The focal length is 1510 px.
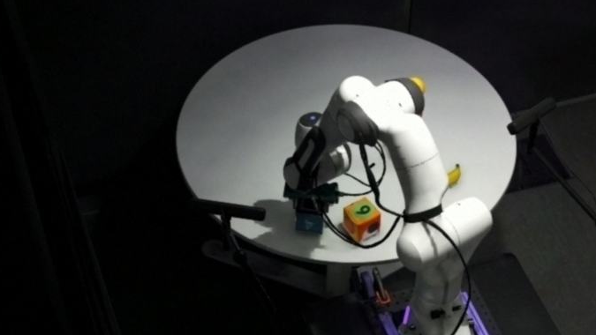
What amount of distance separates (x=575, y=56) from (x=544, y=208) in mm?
599

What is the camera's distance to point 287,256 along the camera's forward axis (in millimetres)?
4129

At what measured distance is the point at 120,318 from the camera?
488.5 cm

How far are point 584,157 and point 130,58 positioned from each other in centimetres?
171.0

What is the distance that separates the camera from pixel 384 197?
4.277 metres

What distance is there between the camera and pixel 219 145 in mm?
4411

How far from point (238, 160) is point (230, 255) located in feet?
2.522

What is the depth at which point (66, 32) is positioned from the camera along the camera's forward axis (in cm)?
461.1

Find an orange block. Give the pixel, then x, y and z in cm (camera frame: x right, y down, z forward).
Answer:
(358,219), at (16.3, 14.0, 411.0)

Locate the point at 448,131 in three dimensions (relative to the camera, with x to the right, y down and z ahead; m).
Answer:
(0.443, -0.106, 4.466)

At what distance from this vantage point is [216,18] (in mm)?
4774

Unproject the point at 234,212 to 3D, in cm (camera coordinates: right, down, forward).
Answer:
(-14.2, 10.0, 339.0)

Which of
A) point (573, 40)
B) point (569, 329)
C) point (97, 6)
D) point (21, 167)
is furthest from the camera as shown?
point (573, 40)

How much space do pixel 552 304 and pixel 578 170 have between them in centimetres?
63.3

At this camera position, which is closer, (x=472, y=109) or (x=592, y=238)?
(x=472, y=109)

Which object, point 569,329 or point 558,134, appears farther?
point 558,134

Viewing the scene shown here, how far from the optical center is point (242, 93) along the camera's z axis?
4568 millimetres

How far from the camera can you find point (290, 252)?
13.537ft
